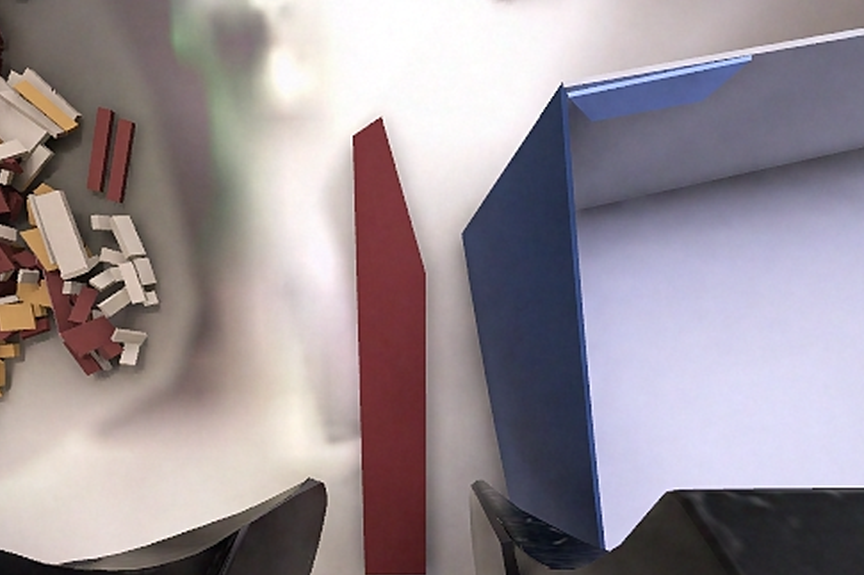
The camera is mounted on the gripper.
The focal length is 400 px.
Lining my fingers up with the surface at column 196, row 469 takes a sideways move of 9.1 cm to the left.
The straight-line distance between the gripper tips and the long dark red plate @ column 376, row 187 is 10.9 cm.
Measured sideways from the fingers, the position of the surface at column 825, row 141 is 15.6 cm to the right.
